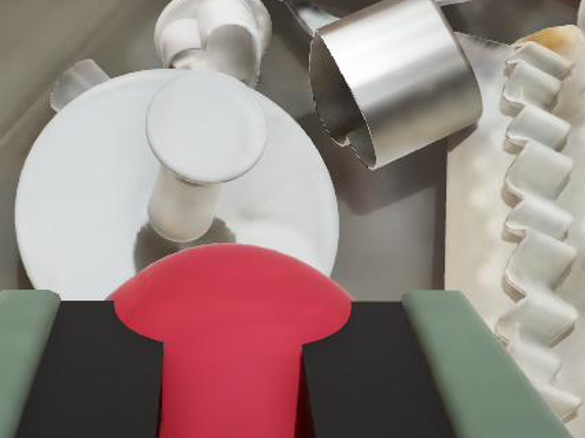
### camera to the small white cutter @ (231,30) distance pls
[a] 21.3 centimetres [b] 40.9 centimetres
a

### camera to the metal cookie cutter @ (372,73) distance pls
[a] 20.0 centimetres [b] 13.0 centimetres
a

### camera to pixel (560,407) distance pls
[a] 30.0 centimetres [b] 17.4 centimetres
b

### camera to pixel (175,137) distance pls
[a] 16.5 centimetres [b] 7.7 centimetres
a

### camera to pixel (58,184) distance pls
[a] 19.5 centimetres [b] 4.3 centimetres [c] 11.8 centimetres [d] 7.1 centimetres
a

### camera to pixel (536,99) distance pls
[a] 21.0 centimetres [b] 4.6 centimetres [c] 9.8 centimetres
a

